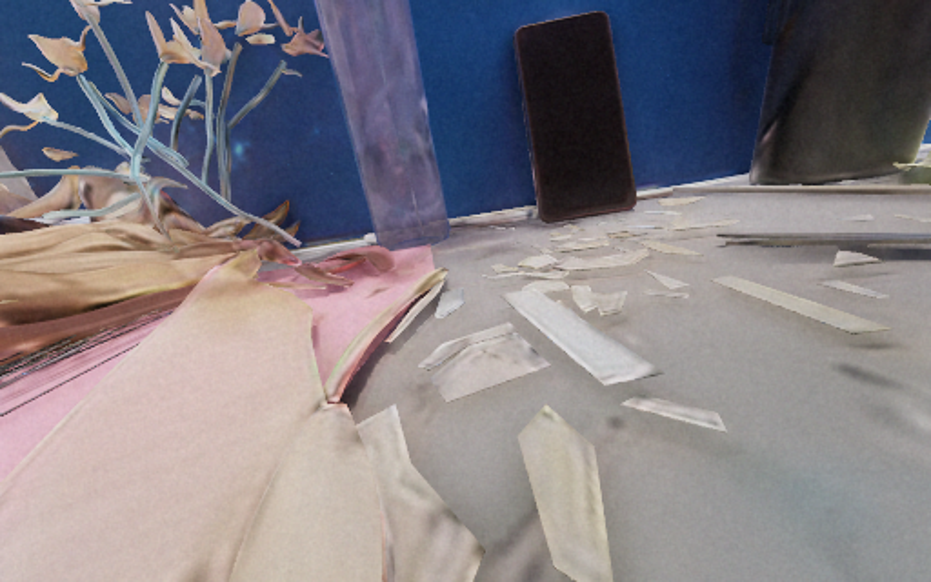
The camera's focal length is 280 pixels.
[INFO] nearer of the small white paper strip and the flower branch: the small white paper strip
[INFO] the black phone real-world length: 16.7 cm
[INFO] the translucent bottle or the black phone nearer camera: the translucent bottle
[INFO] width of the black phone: 8.0 cm
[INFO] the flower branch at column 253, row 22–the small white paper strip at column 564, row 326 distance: 30.0 cm
